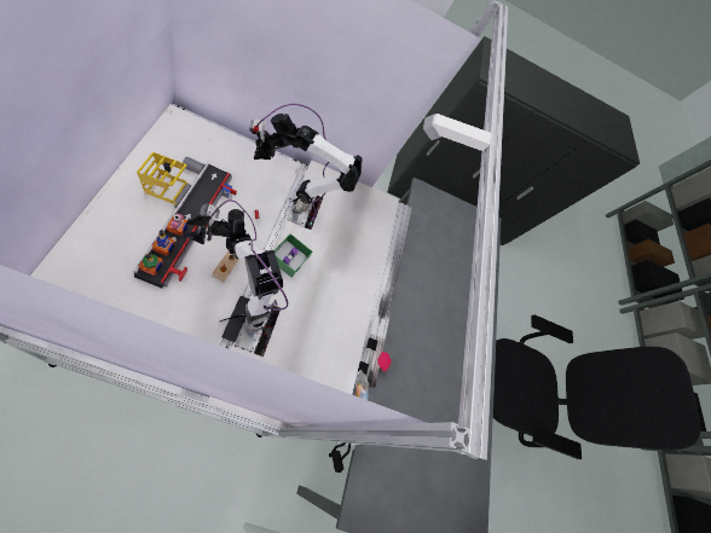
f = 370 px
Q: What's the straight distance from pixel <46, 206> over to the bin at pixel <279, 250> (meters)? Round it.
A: 0.8
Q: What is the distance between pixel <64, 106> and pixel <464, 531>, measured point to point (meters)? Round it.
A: 2.0
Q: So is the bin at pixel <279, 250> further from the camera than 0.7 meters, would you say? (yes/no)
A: yes
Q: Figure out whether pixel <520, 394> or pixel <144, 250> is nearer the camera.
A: pixel <144, 250>
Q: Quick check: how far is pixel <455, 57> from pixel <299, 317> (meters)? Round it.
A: 1.2
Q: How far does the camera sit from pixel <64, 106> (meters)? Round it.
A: 1.0
